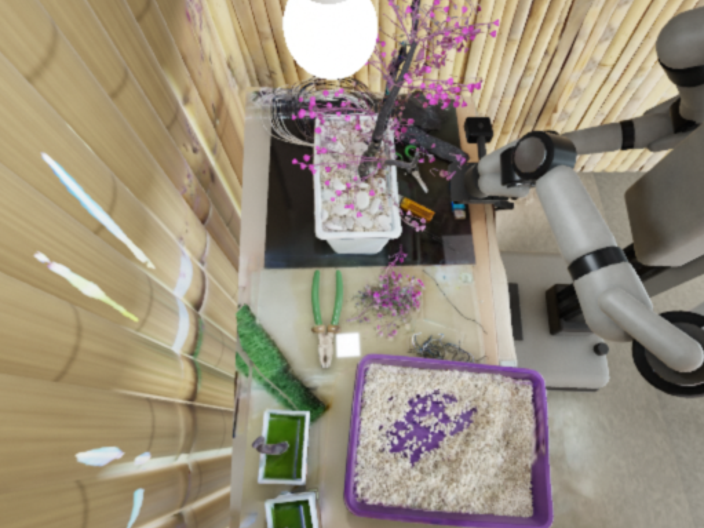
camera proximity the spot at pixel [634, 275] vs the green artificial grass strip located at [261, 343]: the spot at pixel [634, 275]
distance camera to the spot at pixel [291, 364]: 78.7 centimetres
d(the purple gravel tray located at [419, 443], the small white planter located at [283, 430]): 22.6 centimetres
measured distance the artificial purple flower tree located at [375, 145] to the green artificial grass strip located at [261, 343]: 39.7 centimetres
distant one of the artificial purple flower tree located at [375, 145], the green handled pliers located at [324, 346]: the green handled pliers
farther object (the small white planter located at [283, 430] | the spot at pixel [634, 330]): the small white planter located at [283, 430]
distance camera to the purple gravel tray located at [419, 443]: 73.0 centimetres
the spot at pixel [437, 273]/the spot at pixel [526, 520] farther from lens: the spot at pixel [437, 273]
